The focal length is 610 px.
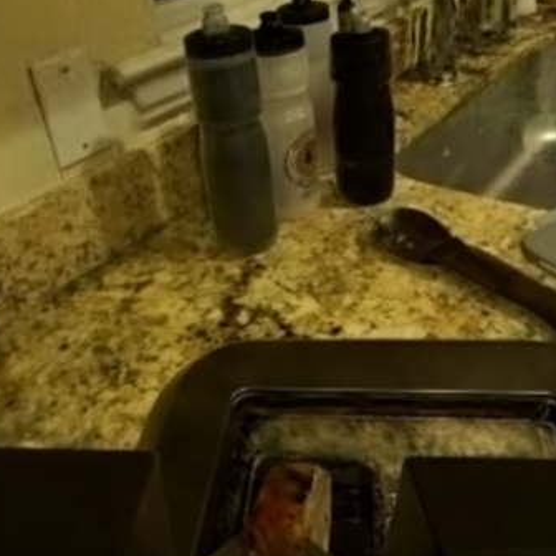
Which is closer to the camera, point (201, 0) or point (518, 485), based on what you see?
point (518, 485)

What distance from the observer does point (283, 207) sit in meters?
0.699

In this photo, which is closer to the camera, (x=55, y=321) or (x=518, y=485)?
(x=518, y=485)

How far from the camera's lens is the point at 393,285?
60.1 centimetres

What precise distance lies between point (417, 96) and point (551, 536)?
1.045 metres

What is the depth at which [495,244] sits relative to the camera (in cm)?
63.9

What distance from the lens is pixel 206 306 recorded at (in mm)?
605

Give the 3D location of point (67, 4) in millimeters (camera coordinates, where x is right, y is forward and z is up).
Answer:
(-212, 578, 275)

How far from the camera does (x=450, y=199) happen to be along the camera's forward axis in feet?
2.371

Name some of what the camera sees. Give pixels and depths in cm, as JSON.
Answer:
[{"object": "dark brown spoon", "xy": [406, 225], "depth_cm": 66.0}]

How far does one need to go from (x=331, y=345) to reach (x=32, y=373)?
0.394 m

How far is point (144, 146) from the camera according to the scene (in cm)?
69.8

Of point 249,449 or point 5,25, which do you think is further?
point 5,25

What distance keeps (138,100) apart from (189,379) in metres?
0.500

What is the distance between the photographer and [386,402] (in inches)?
9.18

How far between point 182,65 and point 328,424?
56.4 centimetres

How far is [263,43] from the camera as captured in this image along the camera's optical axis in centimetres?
59.1

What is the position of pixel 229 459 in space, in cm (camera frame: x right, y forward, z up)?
(-1.8, 22.9, -6.4)
